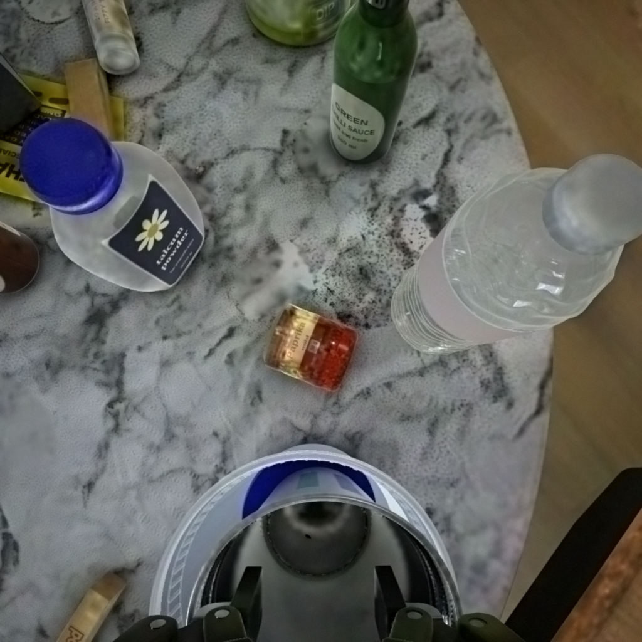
i need the depth for the green bottle at [378, 79]
Answer:
about 23.9cm
I need to know which is nearer the camera, the small jar at [311, 338] or the spot at [42, 223].
Answer:
the small jar at [311, 338]
Say which is nearer to the lens: the spot at [615, 328] or the wooden block at [89, 607].
Answer:
the wooden block at [89, 607]
Based on this photo, what's the distance between the wooden block at [89, 607] and the small jar at [311, 338]?
Answer:
about 21.3cm
how far away is the spot at [69, 503] from the camera in this shot
Answer:
about 29.5cm
Does the spot at [610, 61] appear closer to the camera than the spot at [39, 472] in this picture?
Answer:
no
